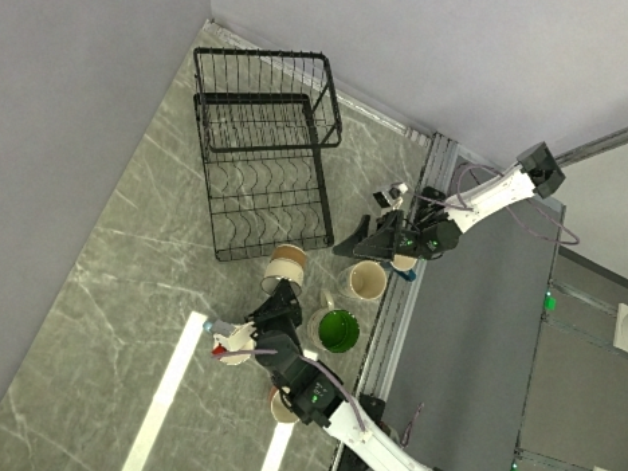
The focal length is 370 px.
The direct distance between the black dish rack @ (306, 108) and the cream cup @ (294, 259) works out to 478 mm.
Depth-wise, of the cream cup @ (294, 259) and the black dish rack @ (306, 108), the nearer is the cream cup.
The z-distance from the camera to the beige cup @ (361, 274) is 989 mm.
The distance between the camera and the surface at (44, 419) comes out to 806 mm.
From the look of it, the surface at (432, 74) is 951 mm from the camera.
